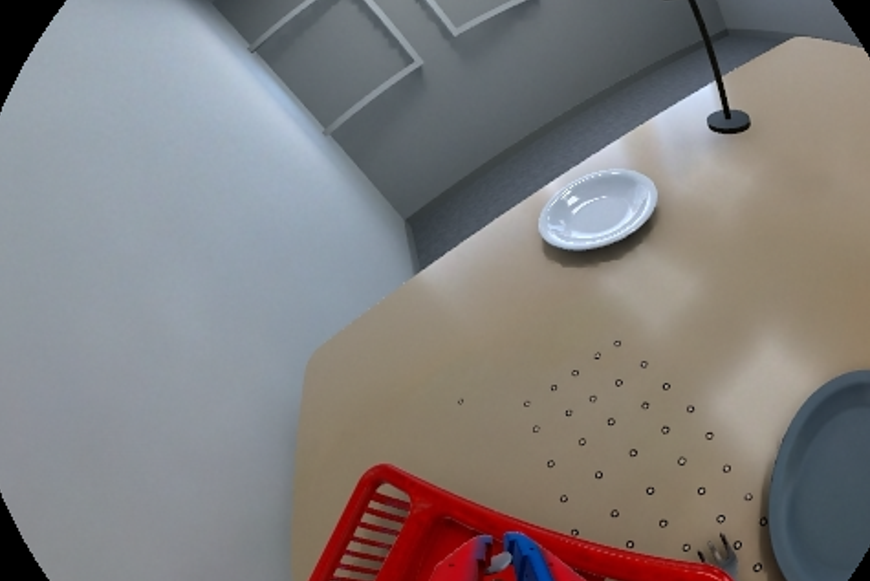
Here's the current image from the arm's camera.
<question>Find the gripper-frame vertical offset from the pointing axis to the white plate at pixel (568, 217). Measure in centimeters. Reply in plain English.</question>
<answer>In the gripper's frame, the vertical correction needed to align with the white plate at pixel (568, 217) is 21.1 centimeters up.</answer>
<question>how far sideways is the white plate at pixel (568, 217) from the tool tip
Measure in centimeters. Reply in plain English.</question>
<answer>The left/right gap between the gripper fingers and the white plate at pixel (568, 217) measures 16.7 centimeters right.</answer>
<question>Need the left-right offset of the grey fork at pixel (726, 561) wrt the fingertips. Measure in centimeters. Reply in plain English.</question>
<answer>The left/right gap between the gripper fingers and the grey fork at pixel (726, 561) measures 17.5 centimeters right.</answer>
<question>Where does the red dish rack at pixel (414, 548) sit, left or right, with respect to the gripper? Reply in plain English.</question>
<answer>With respect to the fingers, the red dish rack at pixel (414, 548) is located on the left.</answer>
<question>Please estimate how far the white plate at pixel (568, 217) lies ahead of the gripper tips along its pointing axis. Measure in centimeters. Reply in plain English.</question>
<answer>The forward offset of the white plate at pixel (568, 217) from the gripper's fingertips along the gripper's axis is 34.2 centimeters.</answer>
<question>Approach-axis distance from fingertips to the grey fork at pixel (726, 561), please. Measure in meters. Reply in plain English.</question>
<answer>Along the tool axis, the grey fork at pixel (726, 561) sits beyond the tool tip by 0.020 meters.</answer>
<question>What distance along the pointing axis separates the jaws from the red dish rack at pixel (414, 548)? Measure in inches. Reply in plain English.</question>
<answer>The along-axis distance from the fingertips to the red dish rack at pixel (414, 548) works out to 4.0 inches.</answer>
